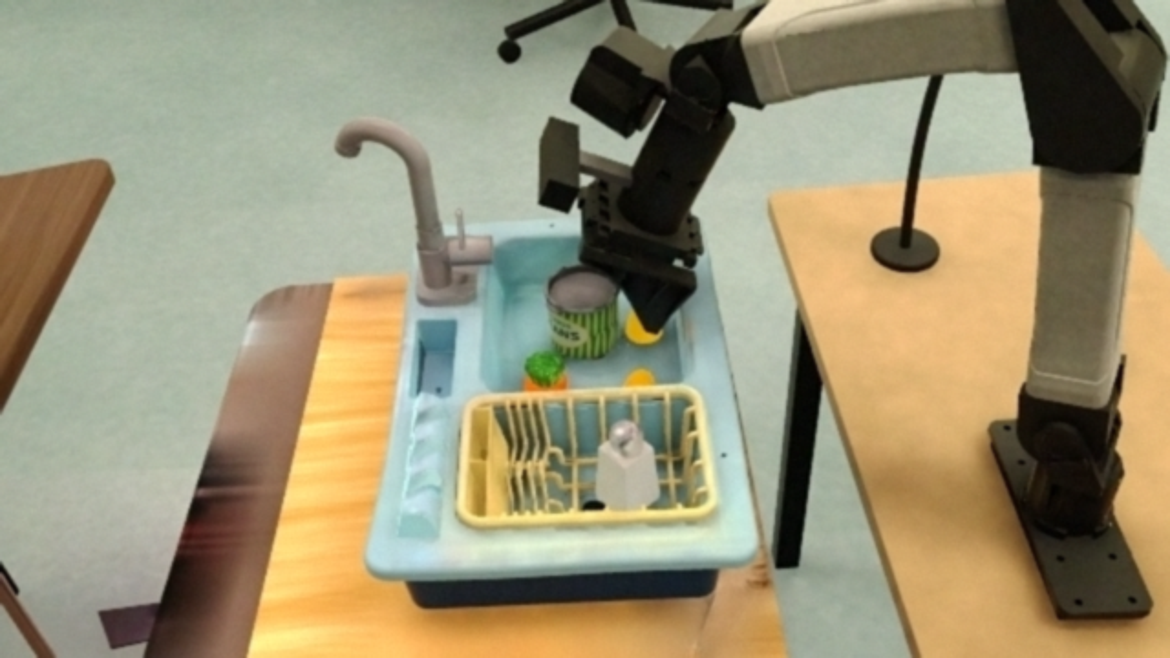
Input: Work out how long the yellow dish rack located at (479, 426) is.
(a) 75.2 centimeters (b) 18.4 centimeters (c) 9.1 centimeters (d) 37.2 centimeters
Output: b
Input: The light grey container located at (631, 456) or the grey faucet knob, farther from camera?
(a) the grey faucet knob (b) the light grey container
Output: a
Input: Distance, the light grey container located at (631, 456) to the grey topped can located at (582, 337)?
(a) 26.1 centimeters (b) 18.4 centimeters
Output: b
